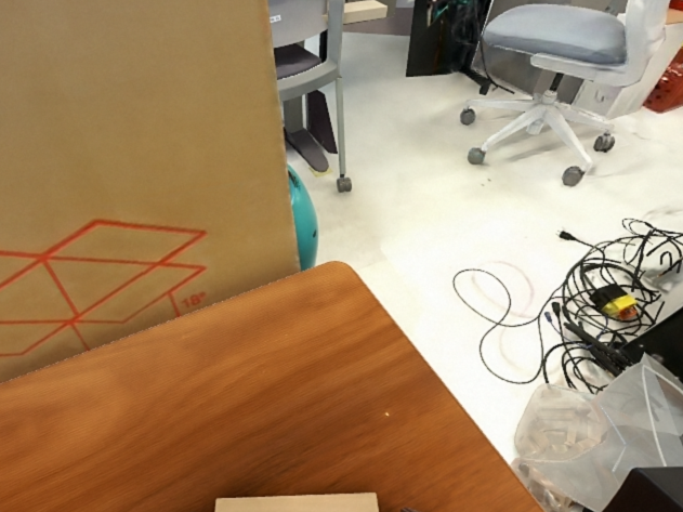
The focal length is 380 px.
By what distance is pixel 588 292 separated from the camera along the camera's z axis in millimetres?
1252

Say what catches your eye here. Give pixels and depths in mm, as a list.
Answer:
- yellow blocky gadget (625, 303): 1180 mm
- swivel chair (588, 41): 1425 mm

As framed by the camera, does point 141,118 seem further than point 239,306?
No

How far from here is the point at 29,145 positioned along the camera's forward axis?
0.142 meters

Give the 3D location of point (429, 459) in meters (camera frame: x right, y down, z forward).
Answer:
(0.036, 0.088, 0.167)

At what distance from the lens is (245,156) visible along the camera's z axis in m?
0.194

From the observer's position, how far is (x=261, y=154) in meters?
0.198

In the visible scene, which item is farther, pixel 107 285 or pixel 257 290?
pixel 257 290

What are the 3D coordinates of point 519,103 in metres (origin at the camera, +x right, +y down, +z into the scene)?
(0.736, -0.648, 1.781)

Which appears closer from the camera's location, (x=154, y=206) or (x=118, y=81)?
(x=118, y=81)

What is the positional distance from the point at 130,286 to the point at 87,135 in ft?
0.263

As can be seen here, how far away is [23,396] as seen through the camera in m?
0.162

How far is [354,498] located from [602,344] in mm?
1116

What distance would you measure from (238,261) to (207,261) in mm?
19

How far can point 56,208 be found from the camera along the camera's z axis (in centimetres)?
15.8

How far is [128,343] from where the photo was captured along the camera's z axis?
0.614 ft

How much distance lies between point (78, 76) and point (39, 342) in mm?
136

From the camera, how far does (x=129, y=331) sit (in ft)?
0.677
